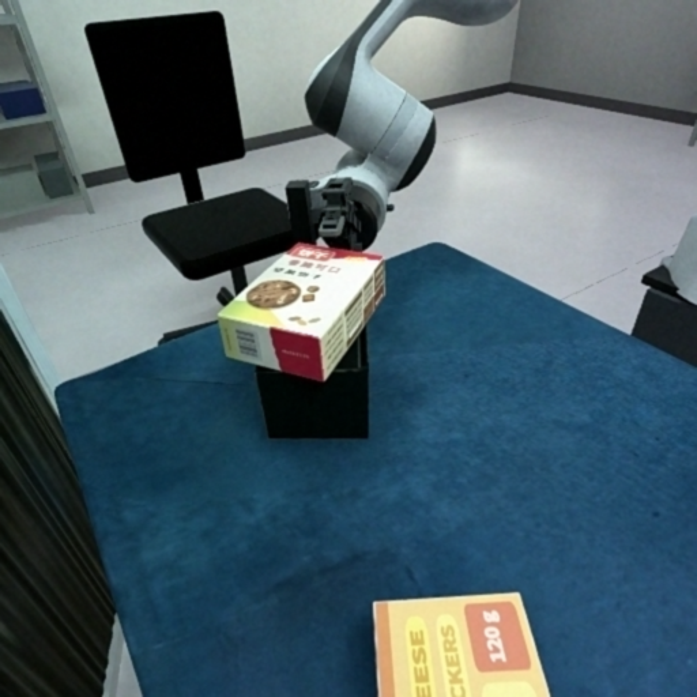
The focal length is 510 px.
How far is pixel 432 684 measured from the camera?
28.6cm

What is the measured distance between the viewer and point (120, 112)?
148.2 centimetres

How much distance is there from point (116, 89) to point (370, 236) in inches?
48.19

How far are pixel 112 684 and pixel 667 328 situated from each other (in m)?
1.09

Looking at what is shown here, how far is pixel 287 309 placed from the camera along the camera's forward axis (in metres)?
0.44

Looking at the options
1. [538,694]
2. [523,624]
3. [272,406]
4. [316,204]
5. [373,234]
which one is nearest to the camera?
[538,694]

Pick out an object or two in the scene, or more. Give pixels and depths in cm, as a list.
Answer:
- black box (343,400): 46.8 cm
- cookie box (334,300): 44.8 cm

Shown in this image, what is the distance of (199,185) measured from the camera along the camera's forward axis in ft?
5.80

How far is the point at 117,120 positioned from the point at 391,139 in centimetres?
118.0

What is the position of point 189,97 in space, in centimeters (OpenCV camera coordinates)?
(-48.7, -77.2, 156.8)

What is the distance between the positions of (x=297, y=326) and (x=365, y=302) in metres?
0.09

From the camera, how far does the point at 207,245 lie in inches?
56.62

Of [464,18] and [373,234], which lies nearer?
[373,234]

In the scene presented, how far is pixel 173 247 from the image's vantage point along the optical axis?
4.730ft

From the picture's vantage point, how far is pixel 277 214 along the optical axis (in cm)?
159.5

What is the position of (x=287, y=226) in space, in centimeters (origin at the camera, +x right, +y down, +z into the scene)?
(-18.0, -36.2, 151.8)

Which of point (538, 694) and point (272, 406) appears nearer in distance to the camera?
point (538, 694)

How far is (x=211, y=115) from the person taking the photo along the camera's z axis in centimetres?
162.9
